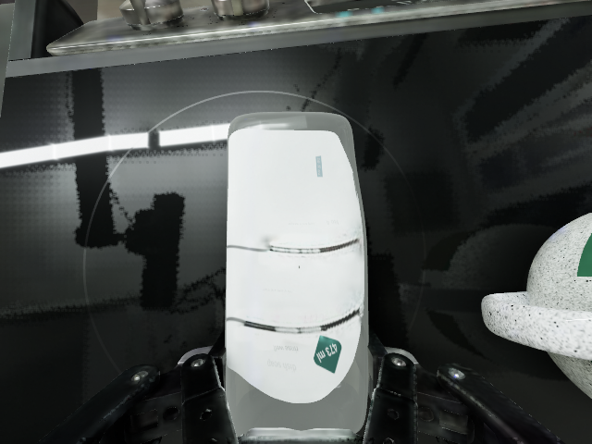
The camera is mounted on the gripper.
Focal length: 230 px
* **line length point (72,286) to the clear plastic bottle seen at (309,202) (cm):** 16.8
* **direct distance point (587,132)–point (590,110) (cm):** 2.0
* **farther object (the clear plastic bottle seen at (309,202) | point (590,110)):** point (590,110)
